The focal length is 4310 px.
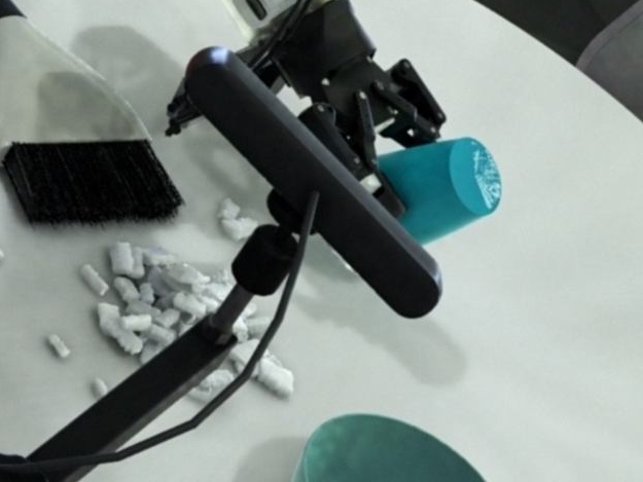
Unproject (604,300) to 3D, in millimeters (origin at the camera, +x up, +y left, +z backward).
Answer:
(-48, -228, -3468)

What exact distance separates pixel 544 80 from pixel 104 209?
22.65 inches

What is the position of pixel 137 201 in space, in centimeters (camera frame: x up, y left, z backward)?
(2.9, 13.8, -322.9)

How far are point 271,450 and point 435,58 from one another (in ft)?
1.85

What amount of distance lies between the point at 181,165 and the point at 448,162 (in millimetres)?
223

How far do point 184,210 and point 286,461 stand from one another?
249mm

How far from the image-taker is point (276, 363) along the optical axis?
3.19 m

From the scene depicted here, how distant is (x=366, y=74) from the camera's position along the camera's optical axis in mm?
3287

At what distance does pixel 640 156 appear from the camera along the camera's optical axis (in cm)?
363.9

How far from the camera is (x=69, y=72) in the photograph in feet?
10.72

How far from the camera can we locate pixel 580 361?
3395mm

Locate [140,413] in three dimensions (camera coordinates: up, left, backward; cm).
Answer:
(-8.6, 9.0, -214.1)

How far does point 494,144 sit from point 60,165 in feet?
1.58

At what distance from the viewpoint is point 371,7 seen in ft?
11.80

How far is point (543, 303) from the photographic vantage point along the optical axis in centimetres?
342.4

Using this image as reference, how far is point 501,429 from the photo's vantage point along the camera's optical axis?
10.777ft

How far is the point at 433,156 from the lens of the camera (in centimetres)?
323.4
